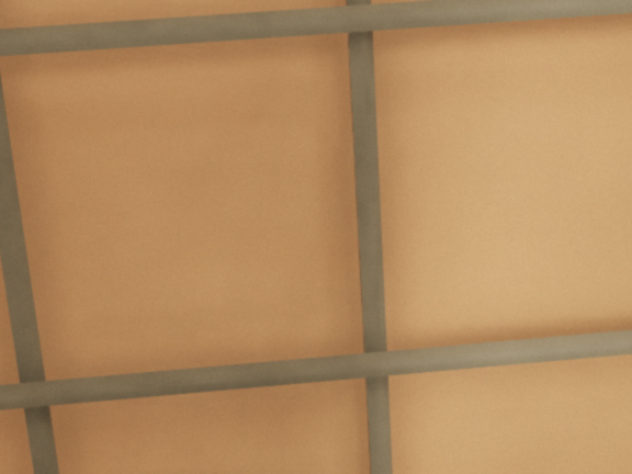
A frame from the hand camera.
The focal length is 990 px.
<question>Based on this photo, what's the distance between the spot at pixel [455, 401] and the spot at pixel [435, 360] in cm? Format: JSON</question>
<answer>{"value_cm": 1.1}</answer>
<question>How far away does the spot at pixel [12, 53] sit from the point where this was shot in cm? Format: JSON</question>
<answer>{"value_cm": 8.2}</answer>
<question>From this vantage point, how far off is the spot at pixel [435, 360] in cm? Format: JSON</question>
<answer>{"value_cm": 9.1}</answer>
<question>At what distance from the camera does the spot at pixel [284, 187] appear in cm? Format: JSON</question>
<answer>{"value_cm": 9.3}</answer>
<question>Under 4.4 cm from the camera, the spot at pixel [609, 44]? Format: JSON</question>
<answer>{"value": false}</answer>
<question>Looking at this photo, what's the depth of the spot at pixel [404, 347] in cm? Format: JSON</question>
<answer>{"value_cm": 9.8}</answer>
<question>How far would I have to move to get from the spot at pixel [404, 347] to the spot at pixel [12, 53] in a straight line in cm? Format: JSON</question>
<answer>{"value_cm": 4.6}</answer>
